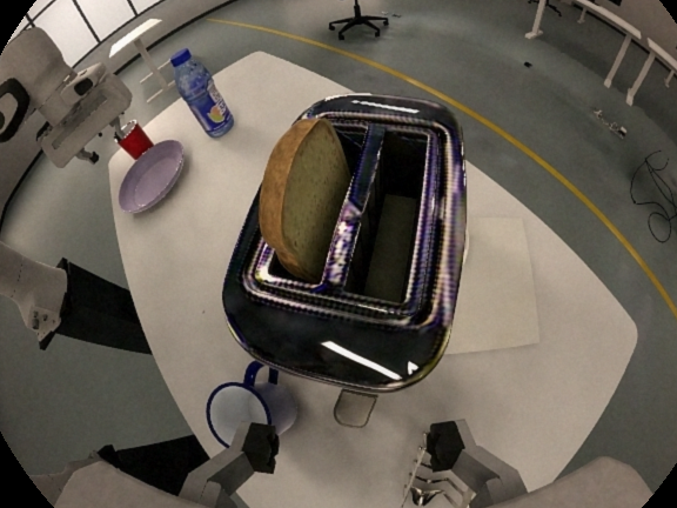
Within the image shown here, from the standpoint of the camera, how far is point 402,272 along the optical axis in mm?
258

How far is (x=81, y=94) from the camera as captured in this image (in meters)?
0.228

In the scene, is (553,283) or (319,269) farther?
(553,283)

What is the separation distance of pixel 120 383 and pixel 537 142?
2661 millimetres

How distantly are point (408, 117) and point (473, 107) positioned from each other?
5.125 ft

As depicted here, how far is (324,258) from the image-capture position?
8.55 inches

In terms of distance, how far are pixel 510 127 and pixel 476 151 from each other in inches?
14.26

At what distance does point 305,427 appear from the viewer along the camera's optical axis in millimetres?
292

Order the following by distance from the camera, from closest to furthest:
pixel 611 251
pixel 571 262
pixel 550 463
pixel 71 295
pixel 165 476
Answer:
1. pixel 550 463
2. pixel 571 262
3. pixel 165 476
4. pixel 71 295
5. pixel 611 251

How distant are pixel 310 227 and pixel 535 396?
1.147ft

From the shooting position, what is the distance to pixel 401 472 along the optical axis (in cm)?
25.2

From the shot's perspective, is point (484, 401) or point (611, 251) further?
point (611, 251)

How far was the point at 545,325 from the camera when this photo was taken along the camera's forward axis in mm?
288

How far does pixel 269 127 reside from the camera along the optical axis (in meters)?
0.507

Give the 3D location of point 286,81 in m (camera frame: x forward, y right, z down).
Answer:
(0.576, -0.134, -0.426)

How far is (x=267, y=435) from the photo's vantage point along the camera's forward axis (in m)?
0.089

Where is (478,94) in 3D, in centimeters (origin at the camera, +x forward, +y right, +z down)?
(139.1, 90.8, -103.0)
